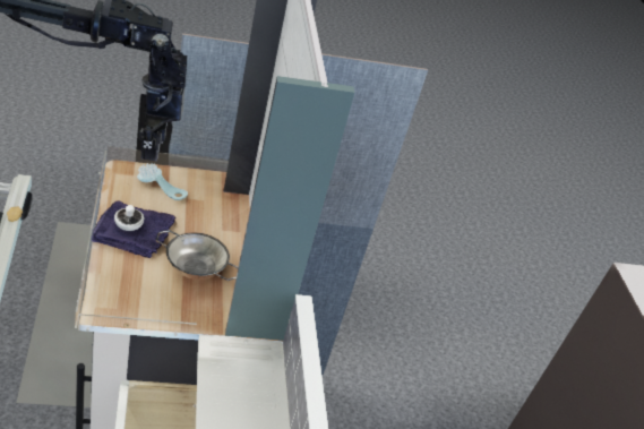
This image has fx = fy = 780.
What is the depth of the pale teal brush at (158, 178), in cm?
136.1
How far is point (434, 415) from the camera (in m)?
1.87
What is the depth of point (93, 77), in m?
2.69
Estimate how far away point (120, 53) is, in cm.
284.8
